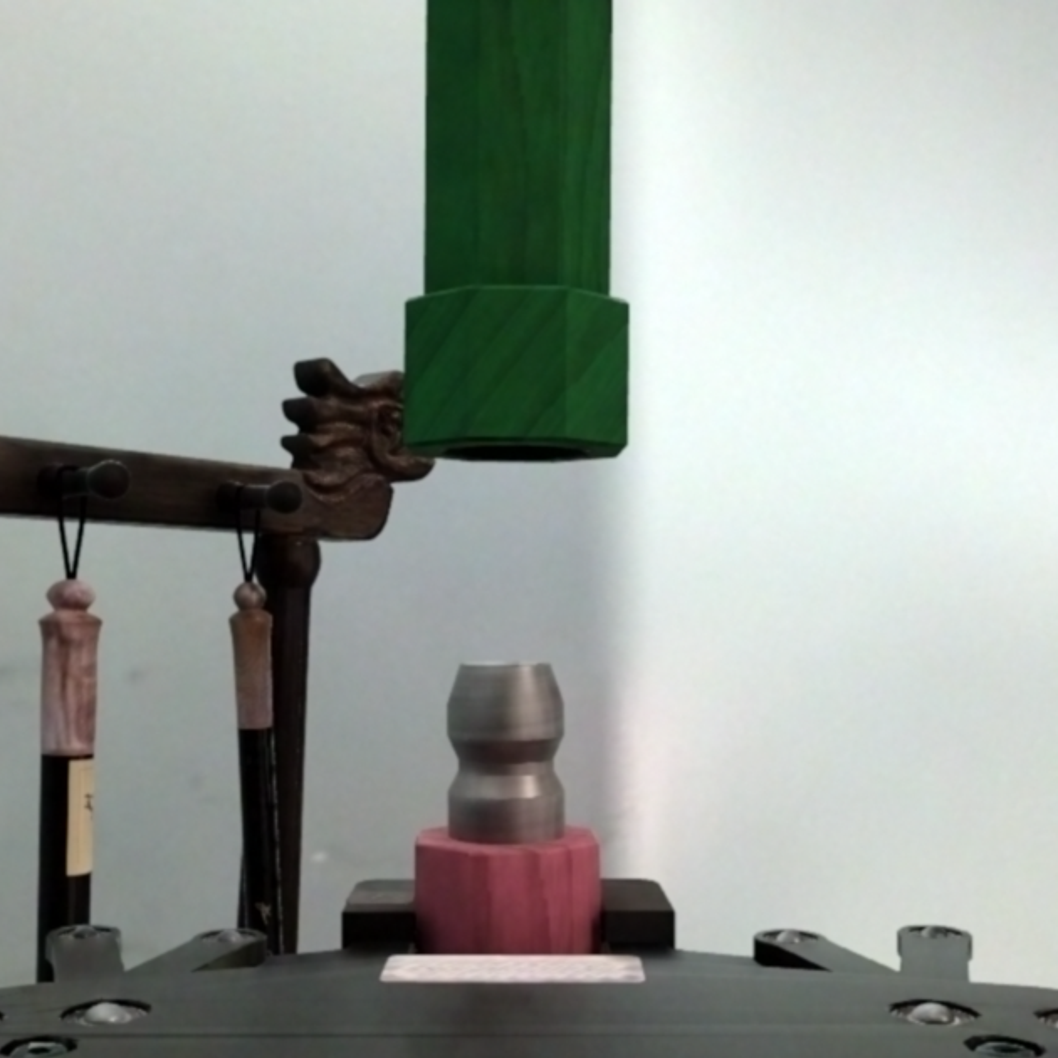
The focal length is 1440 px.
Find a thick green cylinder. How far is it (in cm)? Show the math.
Location: (531, 269)
Opposite edges: (423, 231), (610, 231)
Size in the image = 610 - 423 = 187 px
True size ~ 2.0 cm
Distance = focal length * true size / size in the image = 1440 * 2.0 / 187 = 15.4 cm
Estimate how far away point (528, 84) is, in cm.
14.8
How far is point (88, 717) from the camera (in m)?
0.25
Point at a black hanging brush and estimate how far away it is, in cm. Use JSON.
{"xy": [71, 865], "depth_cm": 24.5}
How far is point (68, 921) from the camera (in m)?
0.24
